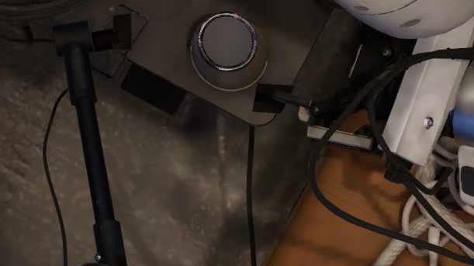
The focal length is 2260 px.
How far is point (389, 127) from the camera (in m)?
1.754
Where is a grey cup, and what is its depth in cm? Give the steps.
Location: (236, 60)
Edges: (202, 79), (256, 24)
Size in the image = √((256 - 202)² + (79 - 24)²) = 77 px
True size ≈ 7.1 cm
Distance = focal length × true size / size in the image = 2260 × 7.1 / 77 = 208.4 cm
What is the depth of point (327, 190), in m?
2.038
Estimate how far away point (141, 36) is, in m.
2.026
